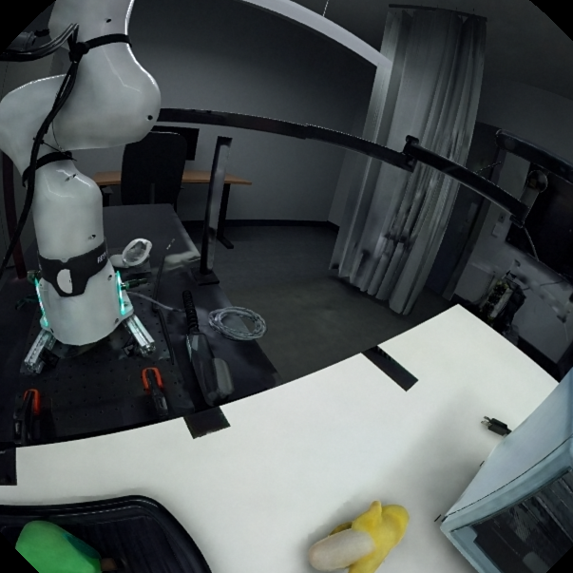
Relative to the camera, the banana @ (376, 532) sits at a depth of 15 centimetres.
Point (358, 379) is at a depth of 39 centimetres.
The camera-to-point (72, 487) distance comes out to 15 centimetres.
